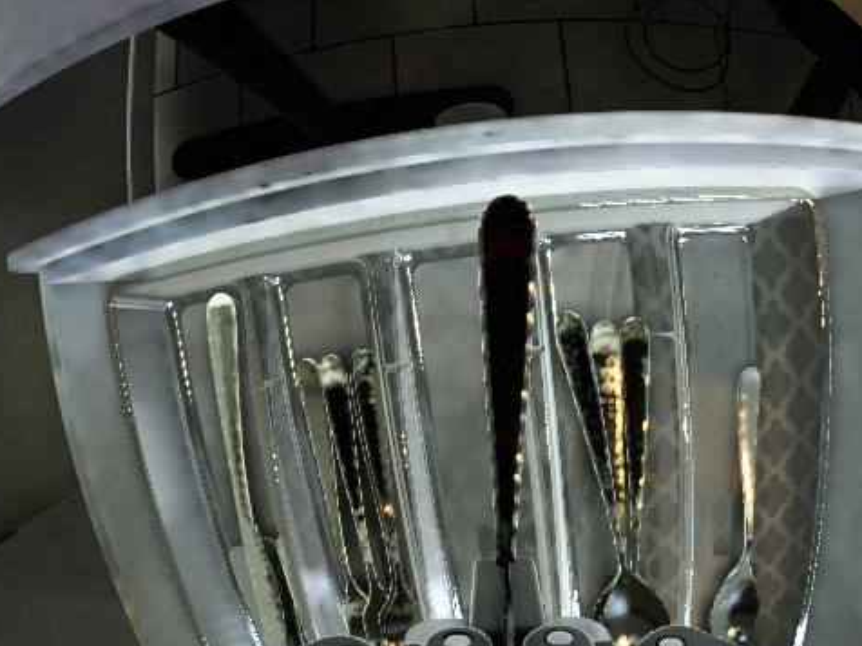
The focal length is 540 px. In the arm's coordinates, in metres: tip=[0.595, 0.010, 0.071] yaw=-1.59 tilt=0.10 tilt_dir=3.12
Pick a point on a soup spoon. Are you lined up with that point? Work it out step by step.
Soup spoon: pixel (605, 333)
Spot straight below the gripper: (500, 437)
Offset right in the picture ≈ 0.048 m
Offset up in the picture ≈ 0.051 m
Picture right, in the arm's axes = (cos(yaw), sin(yaw)) = (cos(-1.59), sin(-1.59)) = (-0.019, -1.000)
Picture up, in the arm's axes = (-sin(yaw), cos(yaw)) = (1.000, -0.019)
Move = offset right × picture right + offset up × picture up = 0.048 × (-0.019, -1.000) + 0.051 × (1.000, -0.019) = (0.050, -0.049) m
Target = tip + move = (0.595, 0.010) + (0.050, -0.049) = (0.645, -0.039) m
Length of the move = √(0.050² + (-0.049)²) = 0.070 m
Lined up (within 0.02 m)? 0.070 ≥ 0.02, so no
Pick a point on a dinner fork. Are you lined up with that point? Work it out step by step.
Dinner fork: pixel (308, 397)
Spot straight below the gripper: (500, 437)
Offset right in the picture ≈ -0.095 m
Offset up in the picture ≈ 0.020 m
Picture right, in the arm's axes = (cos(yaw), sin(yaw)) = (cos(-1.59), sin(-1.59)) = (-0.019, -1.000)
Picture up, in the arm's axes = (-sin(yaw), cos(yaw)) = (1.000, -0.019)
Move = offset right × picture right + offset up × picture up = -0.095 × (-0.019, -1.000) + 0.020 × (1.000, -0.019) = (0.022, 0.095) m
Target = tip + move = (0.595, 0.010) + (0.022, 0.095) = (0.617, 0.105) m
Length of the move = √(0.022² + 0.095²) = 0.098 m
Lined up (within 0.02 m)? 0.098 ≥ 0.02, so no
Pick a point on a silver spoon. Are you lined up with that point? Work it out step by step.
Silver spoon: pixel (623, 614)
Spot straight below the gripper: (500, 437)
Offset right in the picture ≈ 0.067 m
Offset up in the picture ≈ -0.097 m
Picture right, in the arm's axes = (cos(yaw), sin(yaw)) = (cos(-1.59), sin(-1.59)) = (-0.019, -1.000)
Picture up, in the arm's axes = (-sin(yaw), cos(yaw)) = (1.000, -0.019)
Move = offset right × picture right + offset up × picture up = 0.067 × (-0.019, -1.000) + (-0.097) × (1.000, -0.019) = (-0.098, -0.065) m
Target = tip + move = (0.595, 0.010) + (-0.098, -0.065) = (0.497, -0.055) m
Length of the move = √((-0.098)² + (-0.065)²) = 0.118 m
Lined up (within 0.02 m)? 0.118 ≥ 0.02, so no
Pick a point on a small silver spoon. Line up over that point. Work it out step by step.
Small silver spoon: pixel (734, 594)
Spot straight below the gripper: (500, 437)
Offset right in the picture ≈ 0.137 m
Offset up in the picture ≈ -0.097 m
Picture right, in the arm's axes = (cos(yaw), sin(yaw)) = (cos(-1.59), sin(-1.59)) = (-0.019, -1.000)
Picture up, in the arm's axes = (-sin(yaw), cos(yaw)) = (1.000, -0.019)
Move = offset right × picture right + offset up × picture up = 0.137 × (-0.019, -1.000) + (-0.097) × (1.000, -0.019) = (-0.100, -0.135) m
Target = tip + move = (0.595, 0.010) + (-0.100, -0.135) = (0.495, -0.125) m
Length of the move = √((-0.100)² + (-0.135)²) = 0.168 m
Lined up to begin with (within 0.02 m)? 0.168 ≥ 0.02, so no
